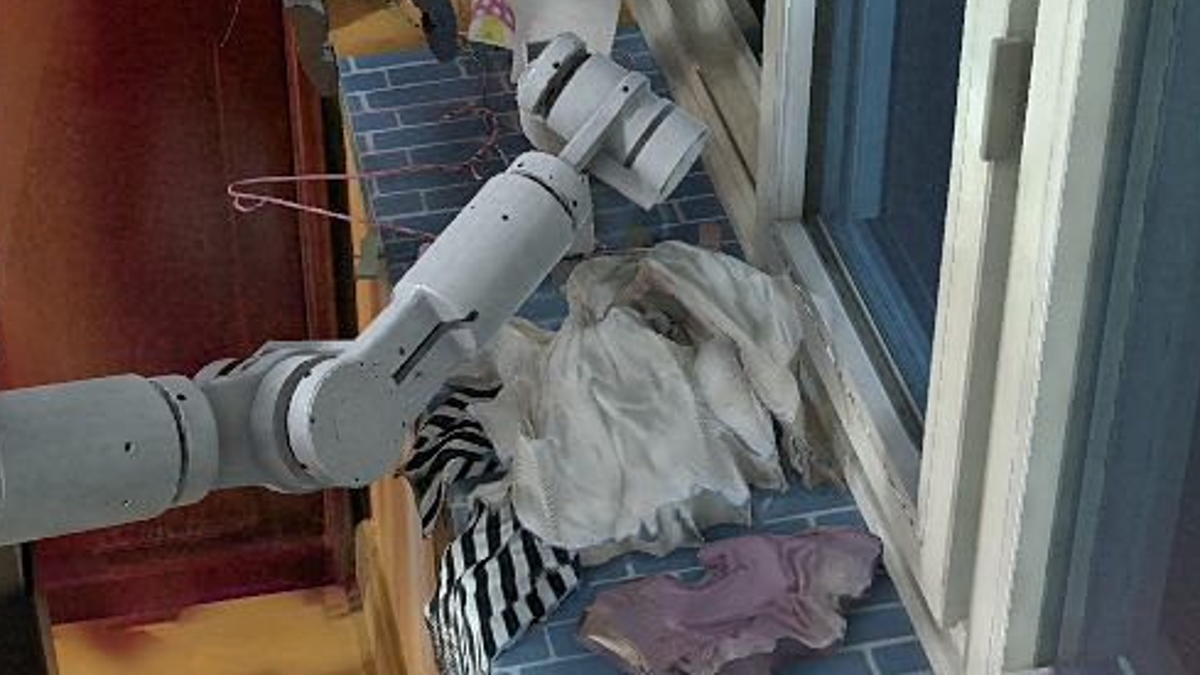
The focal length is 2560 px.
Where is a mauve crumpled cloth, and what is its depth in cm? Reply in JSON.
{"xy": [715, 622], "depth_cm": 193.0}
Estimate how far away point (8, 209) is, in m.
2.803
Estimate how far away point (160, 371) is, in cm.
296.4
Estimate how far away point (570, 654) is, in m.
1.932
